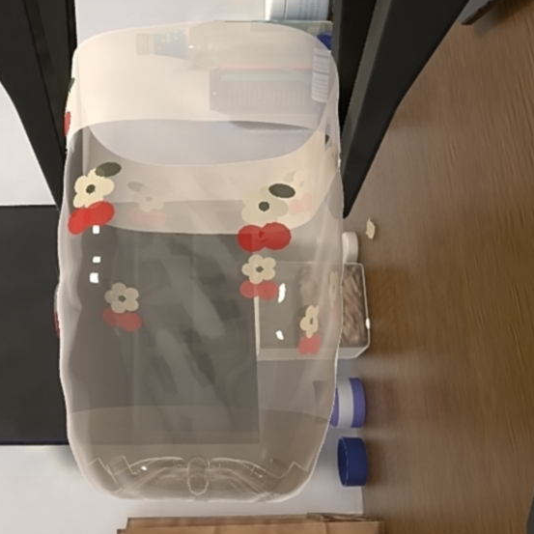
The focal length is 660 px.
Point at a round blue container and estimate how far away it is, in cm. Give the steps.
Position in the image: (356, 465)
Edges: (352, 437), (352, 486)
Apparent size = 486 - 437 = 49 px
Real size ~ 5.1 cm
Distance from the camera = focal length * real size / apparent size = 660 * 5.1 / 49 = 68.7 cm
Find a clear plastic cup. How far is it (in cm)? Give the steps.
Position in the image: (227, 138)
Edges: (194, 501), (203, 21)
Apparent size = sqrt((203 - 194)**2 + (501 - 21)**2) = 480 px
Real size ~ 9.7 cm
Distance from the camera = focal length * real size / apparent size = 660 * 9.7 / 480 = 13.3 cm
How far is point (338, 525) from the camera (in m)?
0.659
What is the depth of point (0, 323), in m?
0.687
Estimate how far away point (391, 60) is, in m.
0.129
